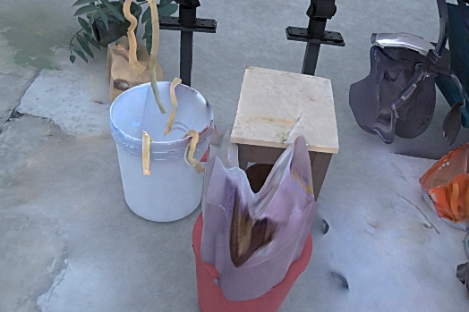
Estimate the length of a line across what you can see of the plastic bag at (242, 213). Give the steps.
Real span ≈ 23.6 cm
Edges: (202, 213), (315, 213)
Span in pixels = 315 - 202 = 113 px
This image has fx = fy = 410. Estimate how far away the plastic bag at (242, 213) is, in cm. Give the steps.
Distance = focal length · real span / span in pixels = 410 · 23.6 / 113 = 85.6 cm
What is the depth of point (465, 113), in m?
1.44
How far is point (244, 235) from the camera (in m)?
0.86
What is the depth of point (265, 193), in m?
0.91
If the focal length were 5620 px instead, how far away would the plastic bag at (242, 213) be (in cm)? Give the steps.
Distance = focal length · real span / span in pixels = 5620 · 23.6 / 113 = 1173.7 cm
